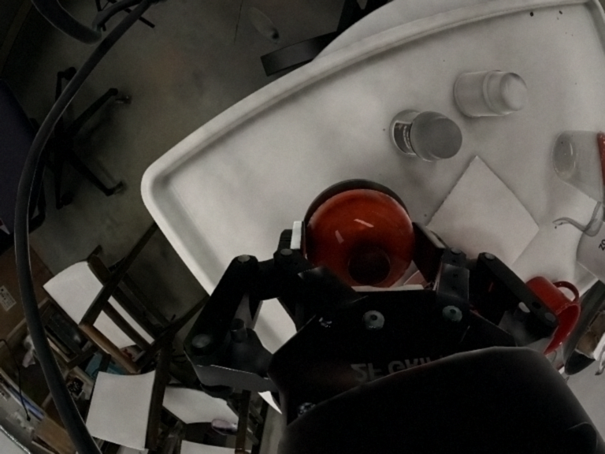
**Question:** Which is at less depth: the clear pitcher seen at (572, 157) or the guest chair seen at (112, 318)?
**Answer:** clear pitcher

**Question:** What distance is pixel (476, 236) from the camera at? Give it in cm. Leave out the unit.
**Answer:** 25.0

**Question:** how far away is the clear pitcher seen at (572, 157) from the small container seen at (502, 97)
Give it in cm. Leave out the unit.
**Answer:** 14.0

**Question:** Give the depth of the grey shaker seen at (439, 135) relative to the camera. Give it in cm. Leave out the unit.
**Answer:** 15.3

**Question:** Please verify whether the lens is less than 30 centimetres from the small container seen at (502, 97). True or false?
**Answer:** true

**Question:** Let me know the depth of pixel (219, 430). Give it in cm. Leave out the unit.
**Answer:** 102.0

